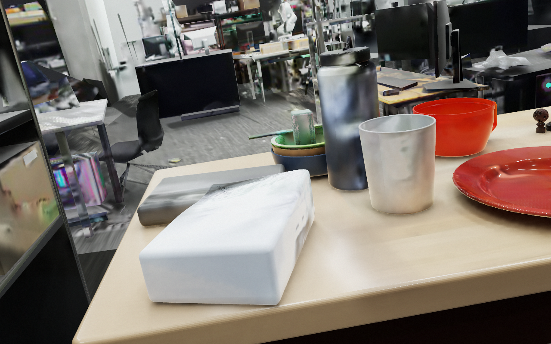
### From this vantage point, how far off is the pale green block in centimetres?
82.9

### From this vantage point, how far off is the red plate in centimetres?
67.8

### From this vantage point, how far off is the grey cup at pixel column 396, row 163 in centimetres?
61.9

### What does the grey cup at pixel column 396, row 163 measure across in centimetres?
9.1

### Give me the direct distance from the red plate at pixel column 506, row 186 to the grey cup at pixel column 396, row 163. Give it in centimetres.
18.2

